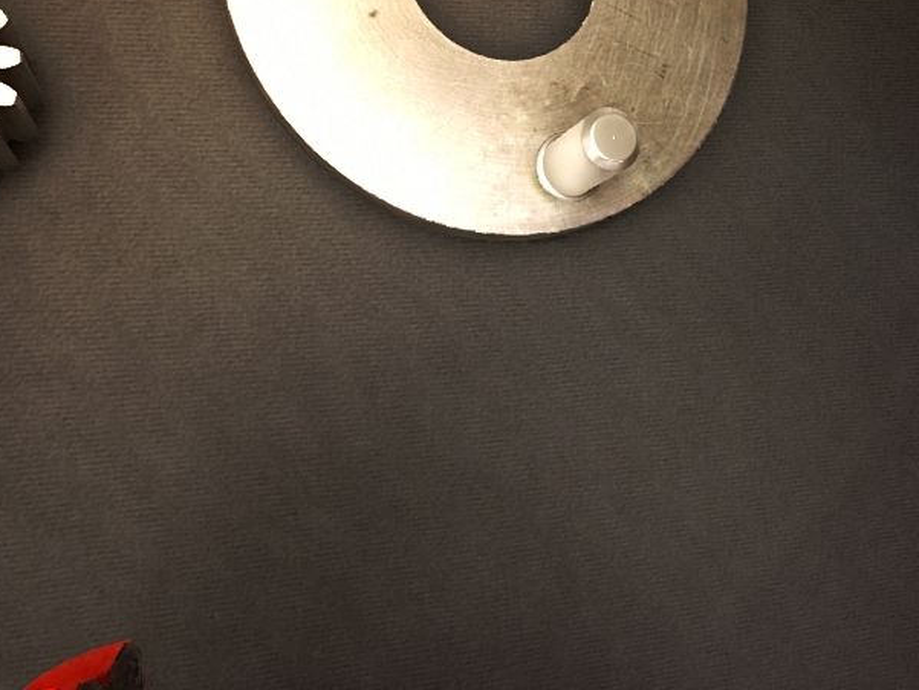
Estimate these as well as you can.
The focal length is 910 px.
[request] State whether the silver plate @ (357, 42) appears left or right of the gripper.
[reply] Left.
[request] State whether the point at (779, 144) appears left or right of the gripper.
[reply] Right.
[request] State whether the point at (802, 257) appears left or right of the gripper.
[reply] Right.
[request] State whether the point at (780, 568) appears left or right of the gripper.
[reply] Right.
